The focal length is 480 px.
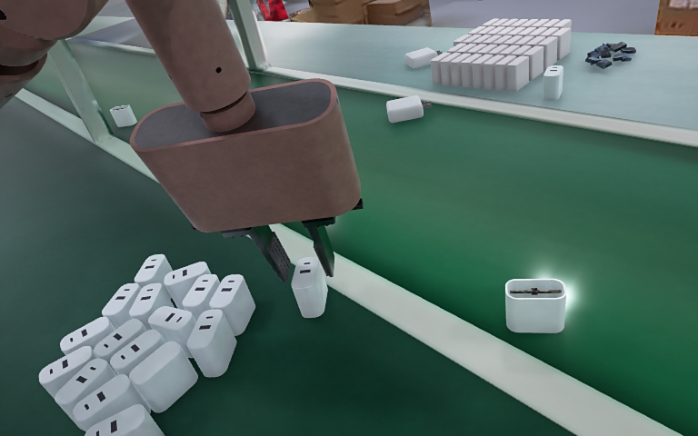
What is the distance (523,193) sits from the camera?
584mm

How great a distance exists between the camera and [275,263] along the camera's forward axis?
0.453 metres

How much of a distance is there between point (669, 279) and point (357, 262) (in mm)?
299

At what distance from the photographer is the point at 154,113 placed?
1.176ft

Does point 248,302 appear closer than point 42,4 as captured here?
No

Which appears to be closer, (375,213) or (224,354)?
(224,354)

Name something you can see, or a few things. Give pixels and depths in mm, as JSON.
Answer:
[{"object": "white charger casing", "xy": [312, 277], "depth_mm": 469}]

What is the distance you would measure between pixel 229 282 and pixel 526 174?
392 mm

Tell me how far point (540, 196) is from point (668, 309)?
20.0 cm

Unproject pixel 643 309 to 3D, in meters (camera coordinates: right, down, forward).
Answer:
(0.253, 0.078, 0.412)

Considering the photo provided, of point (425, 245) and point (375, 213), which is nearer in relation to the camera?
point (425, 245)

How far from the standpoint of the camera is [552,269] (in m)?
0.472

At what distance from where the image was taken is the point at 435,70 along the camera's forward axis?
3.016 ft

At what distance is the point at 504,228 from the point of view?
538 millimetres

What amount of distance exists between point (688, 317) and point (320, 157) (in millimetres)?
331

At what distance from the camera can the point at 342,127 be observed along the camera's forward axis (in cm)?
33.3

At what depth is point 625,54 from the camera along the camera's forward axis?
33.50 inches

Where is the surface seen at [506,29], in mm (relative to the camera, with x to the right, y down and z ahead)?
(322, -385, 981)
